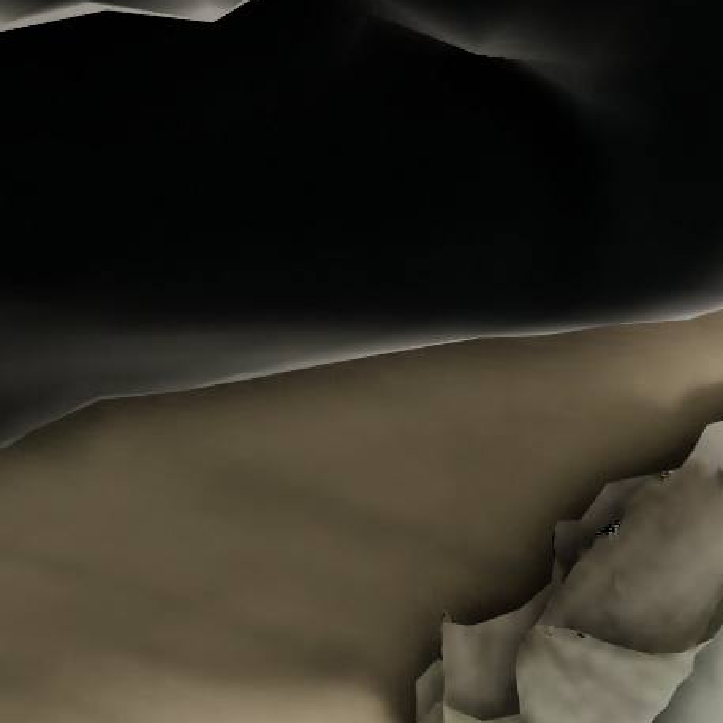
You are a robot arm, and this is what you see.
Seen from the camera, the spot at pixel (484,269) lies at a depth of 4 inches.
The spot at pixel (59,670) appears at a camera distance of 5 inches.
The actual distance between the spot at pixel (488,94) and the spot at pixel (113,628) is close to 2 inches.
Measured from the camera, the spot at pixel (488,94) is 4 inches away.
The spot at pixel (522,182) has a depth from the camera of 4 inches.
The vector from the spot at pixel (522,182) to the spot at pixel (130,557) has a length of 2 inches.
From the lens, the spot at pixel (405,113) is about 4 inches away.
